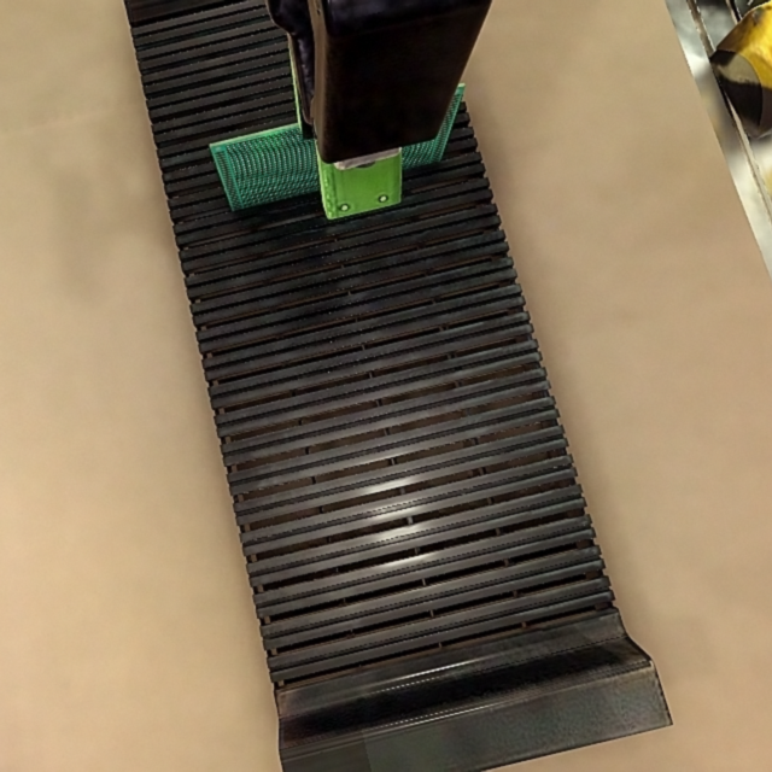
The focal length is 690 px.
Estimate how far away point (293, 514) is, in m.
0.382
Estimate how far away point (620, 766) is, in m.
0.355
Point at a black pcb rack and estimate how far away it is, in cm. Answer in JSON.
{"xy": [417, 712], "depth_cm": 31.8}
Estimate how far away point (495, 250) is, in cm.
37.5
